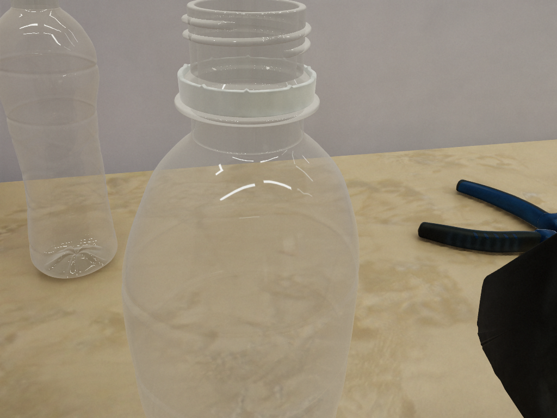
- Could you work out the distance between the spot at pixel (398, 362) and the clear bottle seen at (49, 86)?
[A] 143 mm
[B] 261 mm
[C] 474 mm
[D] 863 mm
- [B] 261 mm
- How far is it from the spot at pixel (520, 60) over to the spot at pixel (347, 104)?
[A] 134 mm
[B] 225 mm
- [B] 225 mm
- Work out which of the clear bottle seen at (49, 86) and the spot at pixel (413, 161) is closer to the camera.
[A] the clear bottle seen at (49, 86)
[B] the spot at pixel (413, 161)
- [A] the clear bottle seen at (49, 86)
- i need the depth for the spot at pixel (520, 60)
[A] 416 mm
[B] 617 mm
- [B] 617 mm
